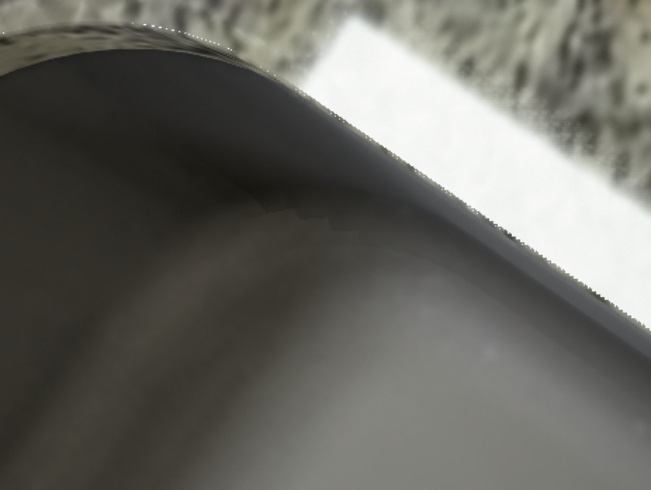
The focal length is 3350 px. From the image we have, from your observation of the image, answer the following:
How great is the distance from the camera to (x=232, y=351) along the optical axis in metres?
0.864

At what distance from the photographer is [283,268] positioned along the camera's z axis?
857 millimetres

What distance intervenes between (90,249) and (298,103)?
0.375 ft

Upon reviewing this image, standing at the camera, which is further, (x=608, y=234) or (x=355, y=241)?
(x=355, y=241)

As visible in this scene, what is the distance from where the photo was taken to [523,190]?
668mm

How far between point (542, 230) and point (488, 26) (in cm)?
4.5

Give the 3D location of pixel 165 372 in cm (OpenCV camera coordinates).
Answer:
(-4.1, 3.3, 86.6)

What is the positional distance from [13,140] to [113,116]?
24 millimetres

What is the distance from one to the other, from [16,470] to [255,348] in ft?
0.227

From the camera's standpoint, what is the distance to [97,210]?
32.28 inches

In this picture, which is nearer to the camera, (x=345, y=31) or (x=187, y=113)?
(x=345, y=31)

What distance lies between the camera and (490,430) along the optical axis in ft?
2.739

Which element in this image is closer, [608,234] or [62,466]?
[608,234]

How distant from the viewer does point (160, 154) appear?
80.2 cm

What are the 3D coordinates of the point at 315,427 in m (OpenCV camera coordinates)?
(-0.003, 0.046, 0.853)

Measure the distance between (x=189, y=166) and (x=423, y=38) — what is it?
14.3cm

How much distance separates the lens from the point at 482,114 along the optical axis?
2.213ft

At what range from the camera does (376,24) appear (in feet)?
2.254

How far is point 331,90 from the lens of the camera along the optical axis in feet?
2.257

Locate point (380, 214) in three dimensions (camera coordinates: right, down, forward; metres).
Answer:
(0.014, -0.008, 0.836)

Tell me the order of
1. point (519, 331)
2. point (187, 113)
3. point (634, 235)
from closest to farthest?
point (634, 235)
point (187, 113)
point (519, 331)

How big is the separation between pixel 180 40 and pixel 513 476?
0.175 metres

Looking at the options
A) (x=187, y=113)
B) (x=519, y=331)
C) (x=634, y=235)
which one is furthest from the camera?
(x=519, y=331)
